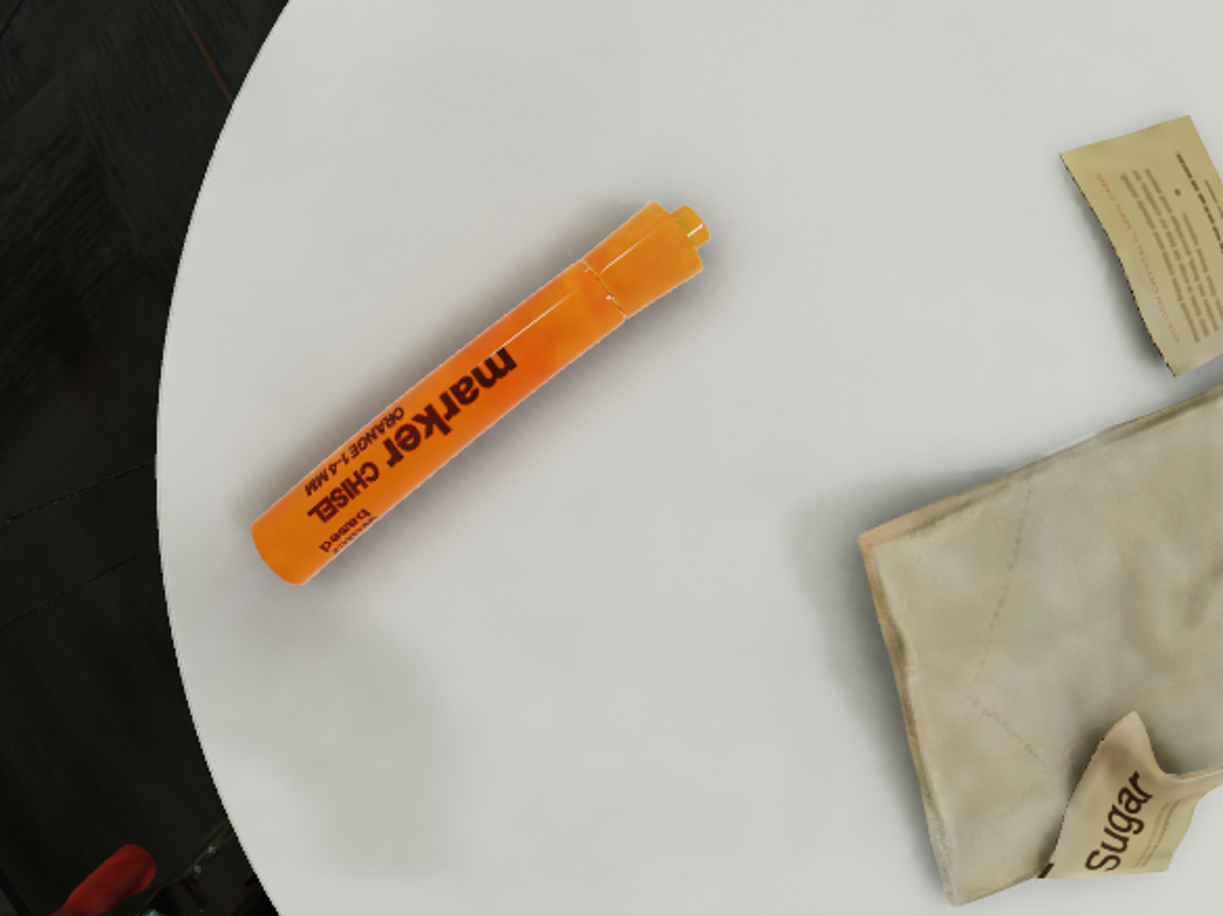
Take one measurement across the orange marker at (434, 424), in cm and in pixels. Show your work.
True span ≈ 1.7 cm
Opposite edges: (407, 391), (457, 452)
Span in the image = sqrt((457 - 407)^2 + (452 - 391)^2) = 79 px
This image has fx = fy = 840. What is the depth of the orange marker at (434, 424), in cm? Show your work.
Distance from the camera = focal length * true span / span in the image = 840 * 1.7 / 79 = 18.1 cm
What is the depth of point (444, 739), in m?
0.19
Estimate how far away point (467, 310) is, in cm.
18.2
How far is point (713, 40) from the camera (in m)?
0.18
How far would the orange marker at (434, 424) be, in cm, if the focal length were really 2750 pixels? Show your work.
Distance from the camera = focal length * true span / span in the image = 2750 * 1.7 / 79 = 59.2 cm
